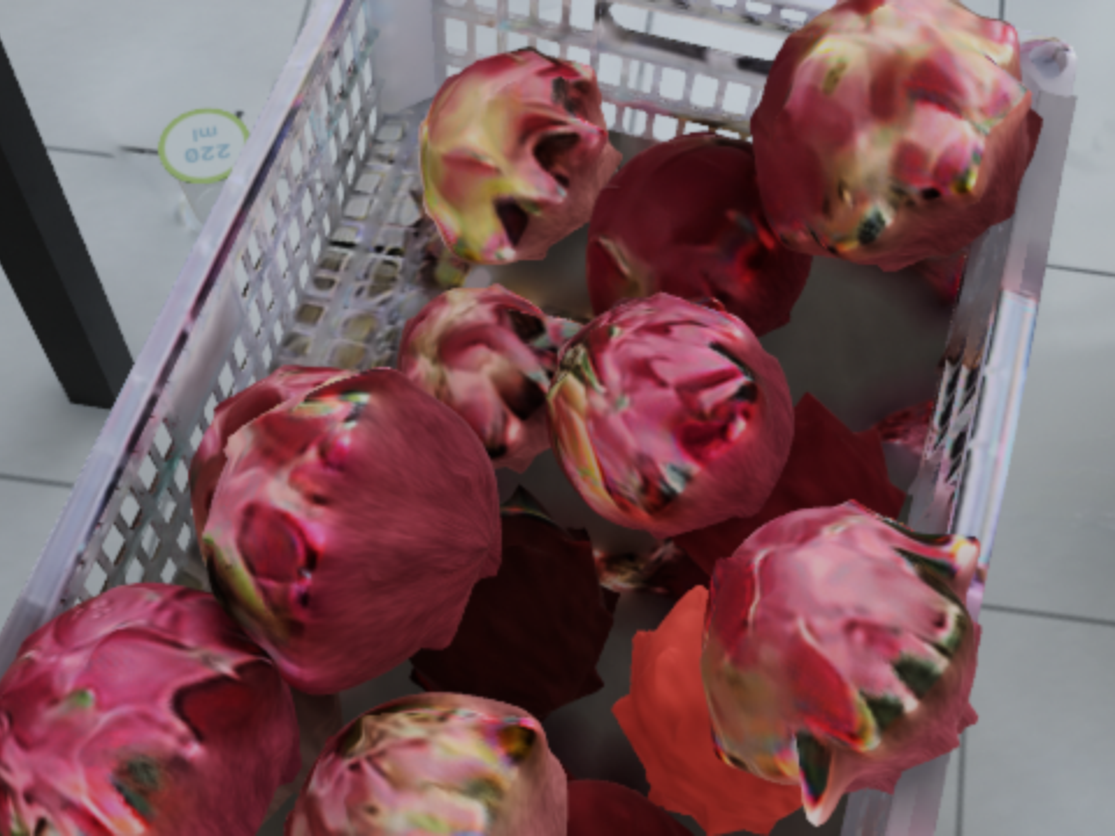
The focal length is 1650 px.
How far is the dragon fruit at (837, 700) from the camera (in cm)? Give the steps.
Real size ≈ 10.2 cm
Edges: (832, 810), (848, 501)
Apparent size = √((848 - 832)² + (810 - 501)²) = 309 px
Depth = focal length × real size / apparent size = 1650 × 10.2 / 309 = 54.5 cm
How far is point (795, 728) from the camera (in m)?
0.529
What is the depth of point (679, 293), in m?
0.695
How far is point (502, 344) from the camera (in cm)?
67.9
